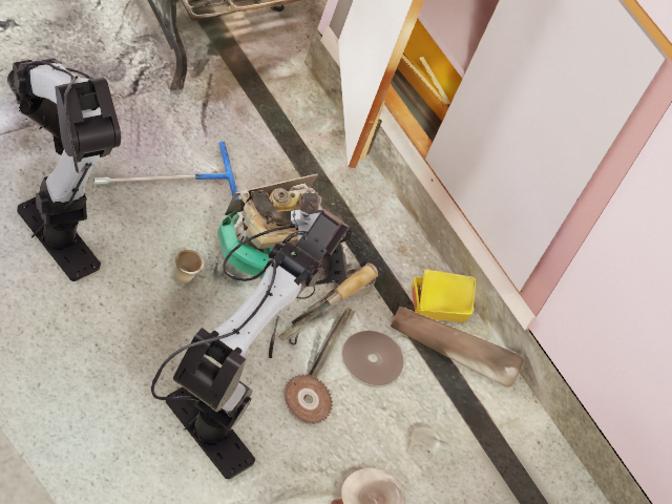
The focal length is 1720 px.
* **camera depth of the cabinet door at x=537, y=91 (m):** 3.1
* **depth margin the wooden handled chisel at x=361, y=274 over the spot at x=620, y=36 (m):** 0.5
* **measured depth of the long metal rod at x=315, y=372 (m):** 3.3
